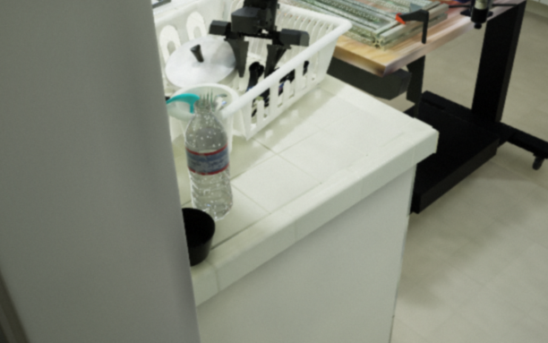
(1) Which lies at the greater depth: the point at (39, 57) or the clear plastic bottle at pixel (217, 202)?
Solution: Depth comparison of the point at (39, 57) and the clear plastic bottle at pixel (217, 202): the farther is the clear plastic bottle at pixel (217, 202).
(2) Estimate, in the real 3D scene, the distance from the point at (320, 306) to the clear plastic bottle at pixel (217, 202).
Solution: From the point at (320, 306) to the clear plastic bottle at pixel (217, 202) it is 37.6 cm.
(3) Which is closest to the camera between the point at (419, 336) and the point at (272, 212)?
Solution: Of the two, the point at (419, 336) and the point at (272, 212), the one nearest the camera is the point at (272, 212).
